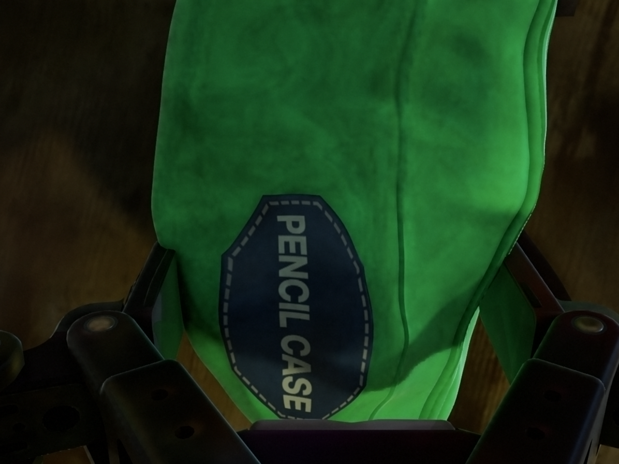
Next: the spot at (164,295) or the spot at (592,0), which is closer to the camera?
Answer:
The spot at (164,295).
Next: the spot at (408,245) or the spot at (187,376), which is closer to the camera?
Answer:
The spot at (187,376).
Next: the spot at (424,271) or the spot at (618,329), which is closer to the camera?
Answer:
The spot at (618,329).
If you measured straight from the spot at (618,329) to the spot at (391,101) with a ruler, what would you get?
Answer:
Roughly 5.9 centimetres.
Please estimate how far the spot at (187,376) lies from the spot at (164,295).
Answer:
Roughly 4.4 centimetres.
